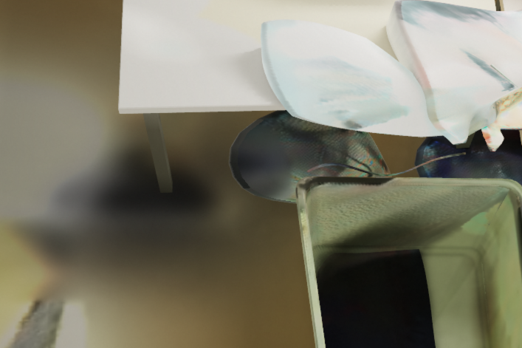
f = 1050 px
Tell me the width of the plastic bag at (x=295, y=69) in the real world. Answer in cm. Leave out the unit. 29
The large white sack at (x=500, y=54) is how far from the plastic bag at (x=295, y=69)? Answer in cm. Leave out the unit. 63
What is the true length of the plastic bag at (x=295, y=69), not its size in pixels? Answer in cm. Leave out the unit. 51
Of the off-white bin at (x=463, y=293) and the large white sack, which is a longer way from the camera? off-white bin
